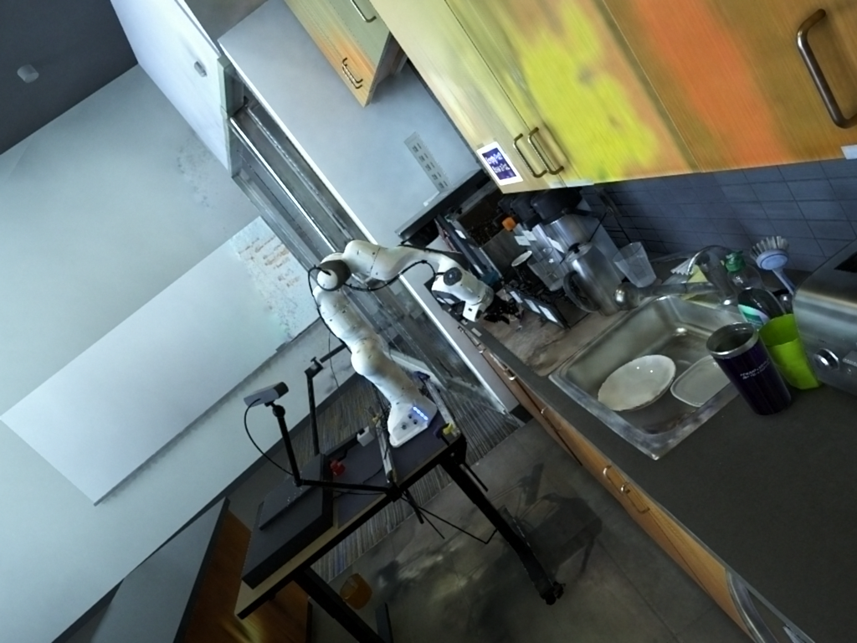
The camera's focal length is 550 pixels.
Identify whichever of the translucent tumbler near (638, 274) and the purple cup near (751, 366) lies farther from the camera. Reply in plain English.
From the camera's viewpoint, the farther of the translucent tumbler near (638, 274) and the purple cup near (751, 366) is the translucent tumbler.
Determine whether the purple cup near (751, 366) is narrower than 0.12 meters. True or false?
True.
